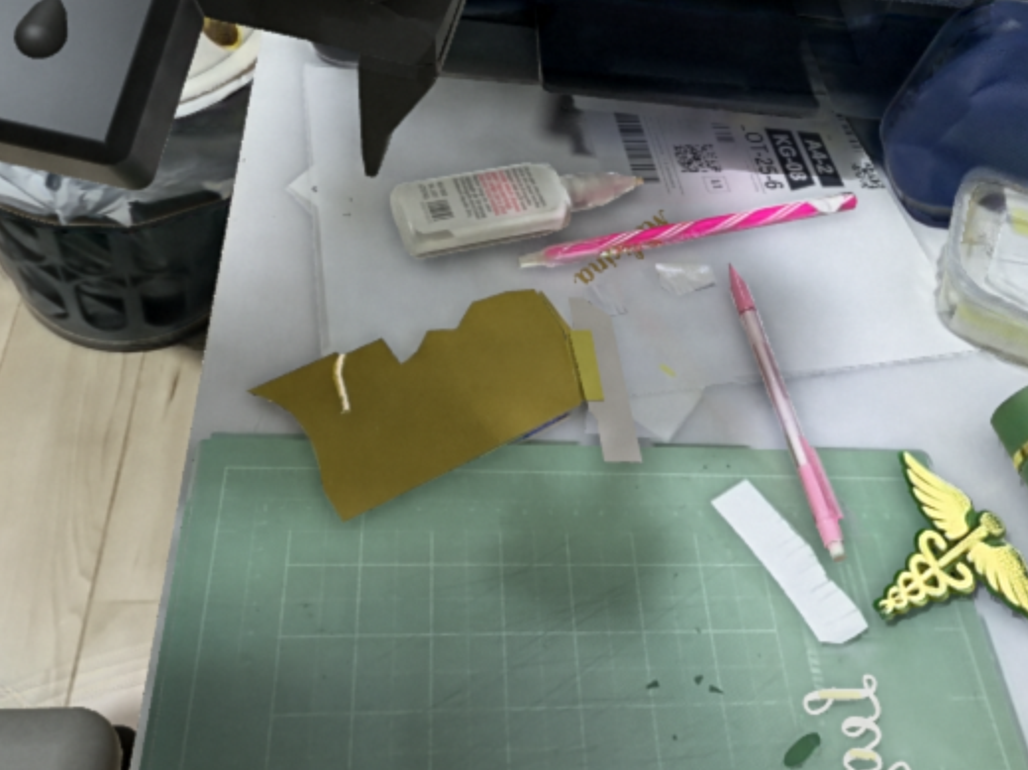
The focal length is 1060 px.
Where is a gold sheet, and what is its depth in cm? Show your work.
Pixel: (361, 448)
Endpoints: (313, 448), (564, 337)
Span in pixels = √((564 - 313)² + (448 - 337)²) = 274 px
Real span ≈ 11.6 cm
Depth = focal length × real span / span in pixels = 1060 × 11.6 / 274 = 44.9 cm
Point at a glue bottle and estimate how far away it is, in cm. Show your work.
Pixel: (434, 220)
Endpoints: (396, 224), (566, 191)
Span in pixels = √((566 - 396)² + (224 - 191)²) = 173 px
Real span ≈ 8.1 cm
Depth = focal length × real span / span in pixels = 1060 × 8.1 / 173 = 49.6 cm
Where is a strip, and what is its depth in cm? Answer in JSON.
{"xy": [595, 373], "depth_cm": 45.4}
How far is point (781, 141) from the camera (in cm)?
58.1
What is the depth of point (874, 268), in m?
0.530
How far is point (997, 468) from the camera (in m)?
0.465
